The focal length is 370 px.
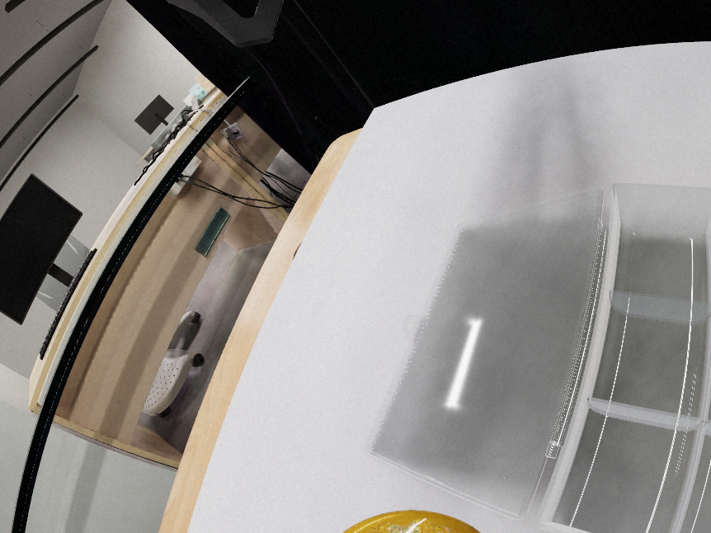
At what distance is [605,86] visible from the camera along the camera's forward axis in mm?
283

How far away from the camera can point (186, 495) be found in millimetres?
329

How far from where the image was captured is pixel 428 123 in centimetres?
41.8

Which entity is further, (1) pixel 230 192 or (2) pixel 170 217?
(1) pixel 230 192

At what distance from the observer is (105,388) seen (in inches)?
41.25

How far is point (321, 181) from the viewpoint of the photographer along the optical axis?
54.1 centimetres

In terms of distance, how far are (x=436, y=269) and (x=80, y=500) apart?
4.543 feet

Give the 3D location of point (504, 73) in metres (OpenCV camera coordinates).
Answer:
(0.175, -0.243, 0.396)

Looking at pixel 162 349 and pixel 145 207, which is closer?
pixel 145 207

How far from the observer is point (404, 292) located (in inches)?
11.08

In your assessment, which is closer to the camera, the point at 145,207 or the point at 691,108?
the point at 691,108

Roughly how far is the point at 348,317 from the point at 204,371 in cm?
157.6

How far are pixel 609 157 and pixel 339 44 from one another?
4.289ft

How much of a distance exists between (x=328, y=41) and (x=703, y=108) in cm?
135.0

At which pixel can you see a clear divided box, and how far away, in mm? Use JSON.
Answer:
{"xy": [512, 322], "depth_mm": 185}

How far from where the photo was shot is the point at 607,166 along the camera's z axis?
23.3 centimetres

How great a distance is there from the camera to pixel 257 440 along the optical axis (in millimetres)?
283

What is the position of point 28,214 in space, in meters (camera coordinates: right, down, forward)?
(-1.358, -0.270, 1.141)
